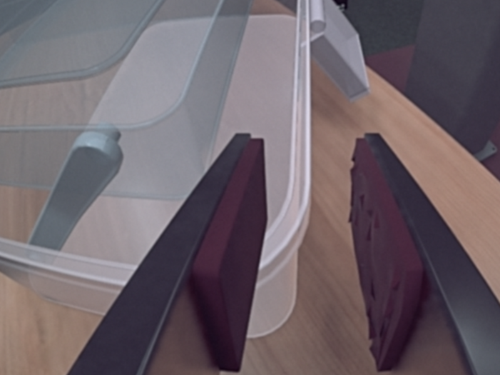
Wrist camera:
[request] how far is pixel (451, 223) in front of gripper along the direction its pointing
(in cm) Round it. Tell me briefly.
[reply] 10 cm or so.
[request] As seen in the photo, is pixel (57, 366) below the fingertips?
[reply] Yes.
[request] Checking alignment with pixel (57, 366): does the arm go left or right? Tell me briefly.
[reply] Left, judging by the image.
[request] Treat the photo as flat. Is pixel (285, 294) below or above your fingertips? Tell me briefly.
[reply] In the photo, pixel (285, 294) is below the fingertips.
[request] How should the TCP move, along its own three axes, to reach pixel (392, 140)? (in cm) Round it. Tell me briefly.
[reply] It's 6 cm right, 4 cm down and 15 cm forward.
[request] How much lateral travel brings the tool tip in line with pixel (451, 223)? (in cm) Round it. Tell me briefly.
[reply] 9 cm right, roughly.
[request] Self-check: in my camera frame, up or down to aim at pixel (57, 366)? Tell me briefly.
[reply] Down, in the image.
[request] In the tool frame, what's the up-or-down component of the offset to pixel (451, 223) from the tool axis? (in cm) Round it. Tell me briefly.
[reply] Roughly 8 cm down.
